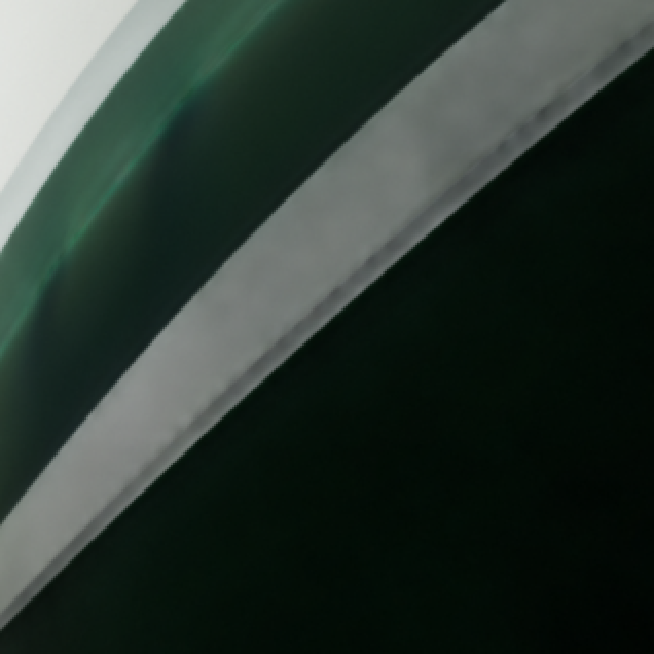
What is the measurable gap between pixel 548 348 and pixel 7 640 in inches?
17.61

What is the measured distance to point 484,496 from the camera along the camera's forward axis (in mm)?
201

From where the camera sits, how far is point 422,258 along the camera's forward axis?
254 mm

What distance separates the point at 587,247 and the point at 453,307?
0.183 feet

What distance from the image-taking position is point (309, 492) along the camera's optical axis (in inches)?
9.94

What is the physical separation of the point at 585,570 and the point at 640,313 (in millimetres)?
83

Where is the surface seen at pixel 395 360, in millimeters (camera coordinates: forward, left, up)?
(246, -27, -13)

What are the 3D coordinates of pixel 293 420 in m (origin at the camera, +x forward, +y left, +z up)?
(0.272, 0.015, -0.041)

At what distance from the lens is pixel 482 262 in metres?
0.234

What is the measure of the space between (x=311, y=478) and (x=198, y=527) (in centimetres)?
7.6

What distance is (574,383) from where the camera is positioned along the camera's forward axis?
0.193 m

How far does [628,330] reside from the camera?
7.36 inches

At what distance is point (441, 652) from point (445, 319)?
12.1 centimetres

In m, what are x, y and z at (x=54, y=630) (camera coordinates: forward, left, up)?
(0.359, 0.184, -0.196)

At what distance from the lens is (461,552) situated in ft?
0.654

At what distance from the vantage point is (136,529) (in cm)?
32.6

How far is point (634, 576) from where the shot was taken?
0.159 m
